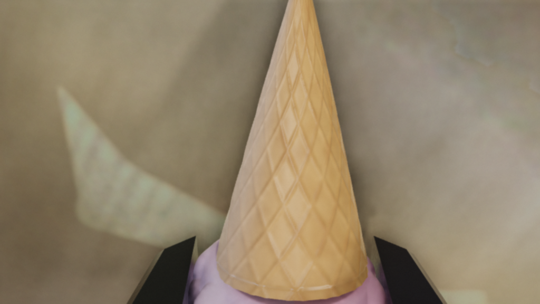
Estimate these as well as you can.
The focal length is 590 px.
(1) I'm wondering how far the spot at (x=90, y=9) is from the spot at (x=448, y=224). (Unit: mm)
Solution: 97 millimeters
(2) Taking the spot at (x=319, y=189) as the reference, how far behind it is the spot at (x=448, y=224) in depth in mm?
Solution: 38 millimeters
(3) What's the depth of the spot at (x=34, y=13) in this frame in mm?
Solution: 123 millimeters
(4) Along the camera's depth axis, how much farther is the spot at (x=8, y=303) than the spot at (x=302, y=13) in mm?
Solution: 50 millimeters
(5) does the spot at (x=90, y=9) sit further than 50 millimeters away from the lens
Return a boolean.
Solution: true
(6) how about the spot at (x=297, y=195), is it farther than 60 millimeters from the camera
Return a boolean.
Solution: true
